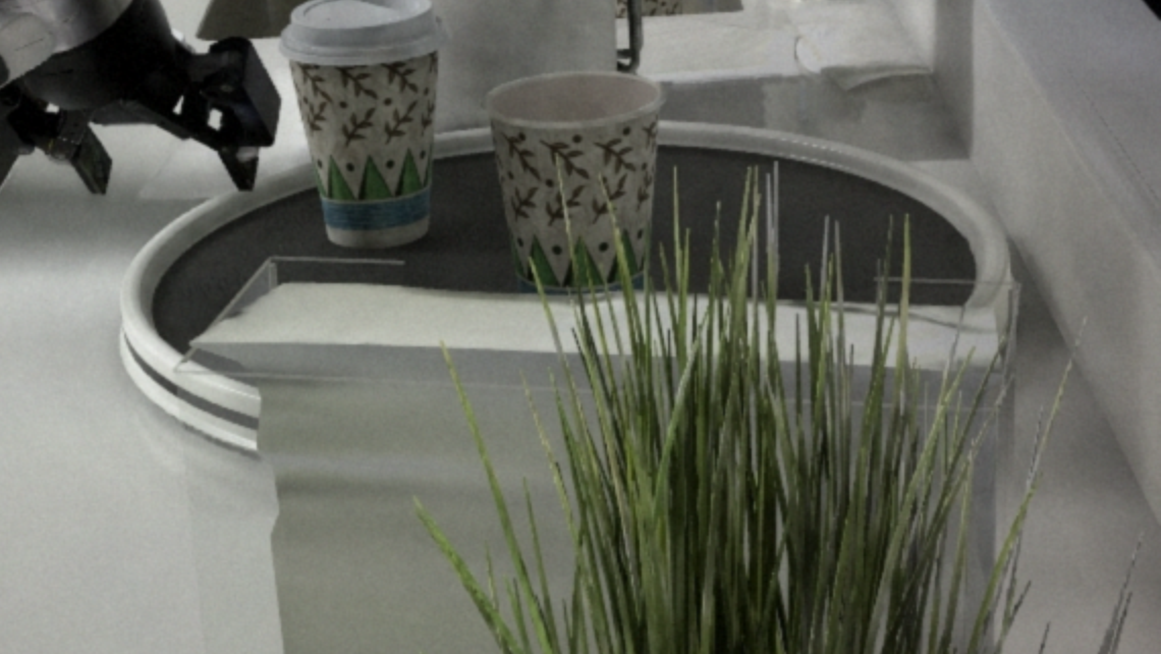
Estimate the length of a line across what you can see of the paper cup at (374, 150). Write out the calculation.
Actual span ≈ 6.5 cm
Endpoints: (311, 155), (433, 147)
Apparent span = √((433 - 311)² + (155 - 147)²) = 122 px
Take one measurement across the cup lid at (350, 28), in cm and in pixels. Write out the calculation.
Actual span ≈ 8.9 cm
Endpoints: (283, 28), (447, 28)
Apparent span = 447 - 283 = 164 px
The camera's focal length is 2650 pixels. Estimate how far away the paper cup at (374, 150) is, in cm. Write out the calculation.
Depth = focal length · actual span / apparent span = 2650 · 6.5 / 122 = 141.2 cm
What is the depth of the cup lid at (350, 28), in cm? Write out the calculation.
Depth = focal length · actual span / apparent span = 2650 · 8.9 / 164 = 143.8 cm
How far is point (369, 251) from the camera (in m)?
1.42
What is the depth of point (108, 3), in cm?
117.6
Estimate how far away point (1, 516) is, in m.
1.18
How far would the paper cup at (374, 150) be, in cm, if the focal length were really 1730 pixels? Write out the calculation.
Depth = focal length · actual span / apparent span = 1730 · 6.5 / 122 = 92.2 cm
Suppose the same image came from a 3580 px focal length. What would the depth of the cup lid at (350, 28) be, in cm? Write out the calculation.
Depth = focal length · actual span / apparent span = 3580 · 8.9 / 164 = 194.3 cm
